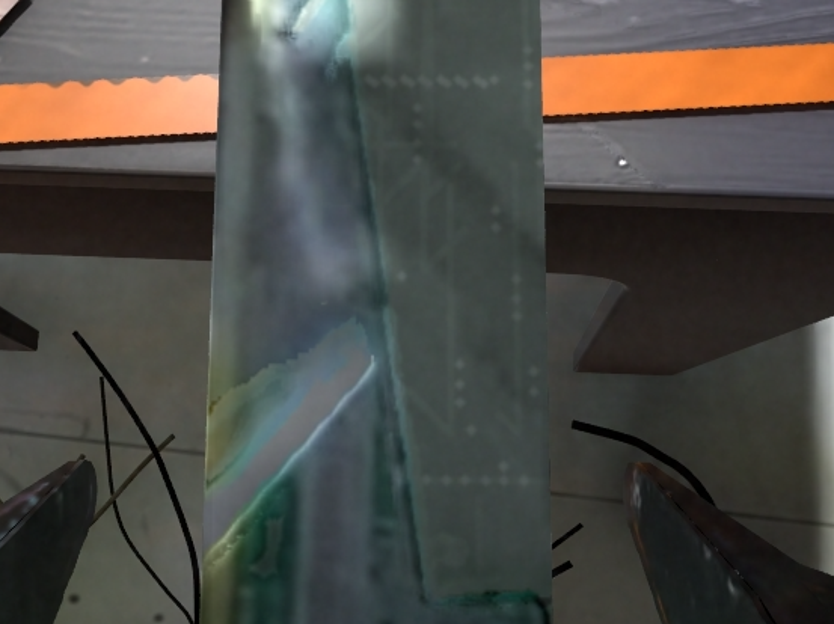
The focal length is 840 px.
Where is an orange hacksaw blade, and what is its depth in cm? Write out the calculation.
Position in the image: (670, 91)
Opposite edges: (746, 48), (749, 106)
Apparent size = √((749 - 746)² + (106 - 48)²) = 58 px
Actual size ≈ 1.6 cm
Depth = focal length · actual size / apparent size = 840 · 1.6 / 58 = 23.2 cm
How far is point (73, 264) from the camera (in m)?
0.599
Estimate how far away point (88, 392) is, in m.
0.586
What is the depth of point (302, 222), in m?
0.116
